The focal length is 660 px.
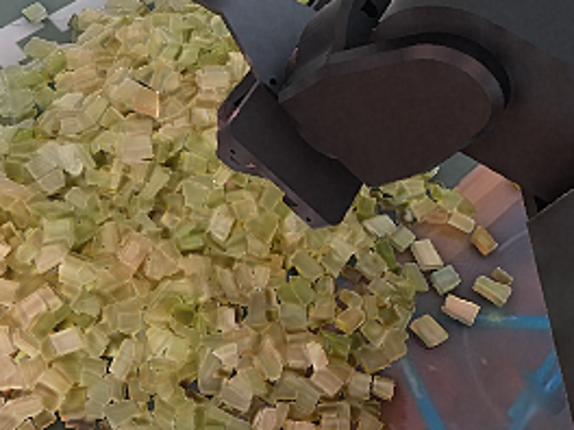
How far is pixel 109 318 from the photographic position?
394 mm

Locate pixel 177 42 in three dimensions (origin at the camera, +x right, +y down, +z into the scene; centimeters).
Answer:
(-7.8, -12.2, 45.7)

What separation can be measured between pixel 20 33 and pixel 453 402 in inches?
16.49

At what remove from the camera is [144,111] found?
409mm

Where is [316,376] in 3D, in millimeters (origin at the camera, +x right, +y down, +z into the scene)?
(16, 94, 391)

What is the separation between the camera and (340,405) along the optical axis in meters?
0.386

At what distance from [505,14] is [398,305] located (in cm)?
25.3

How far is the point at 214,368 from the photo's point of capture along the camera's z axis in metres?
0.384

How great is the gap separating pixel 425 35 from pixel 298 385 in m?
0.242

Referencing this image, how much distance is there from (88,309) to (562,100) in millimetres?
285

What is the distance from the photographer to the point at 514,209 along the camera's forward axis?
470 millimetres

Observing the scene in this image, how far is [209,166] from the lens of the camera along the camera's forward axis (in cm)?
43.8

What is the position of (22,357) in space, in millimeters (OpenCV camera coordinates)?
(-156, 84, 380)

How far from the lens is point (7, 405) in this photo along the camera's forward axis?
0.365 meters

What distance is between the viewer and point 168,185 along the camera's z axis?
1.388ft

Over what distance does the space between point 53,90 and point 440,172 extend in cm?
29.3

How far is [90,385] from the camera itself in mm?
372
